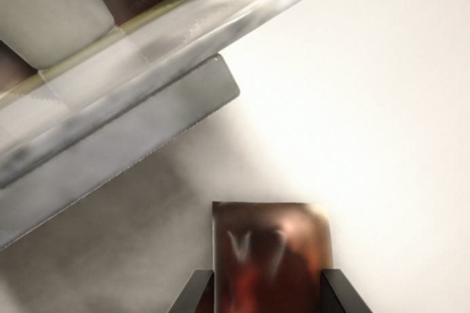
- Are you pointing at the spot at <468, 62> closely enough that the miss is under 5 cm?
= no
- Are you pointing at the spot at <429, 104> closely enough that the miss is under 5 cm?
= no
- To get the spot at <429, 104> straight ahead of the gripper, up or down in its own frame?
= up
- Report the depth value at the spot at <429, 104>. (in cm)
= 13.2
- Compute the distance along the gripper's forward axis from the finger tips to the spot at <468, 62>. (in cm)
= 2.8
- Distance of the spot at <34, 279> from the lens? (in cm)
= 11.6
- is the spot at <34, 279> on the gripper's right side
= no
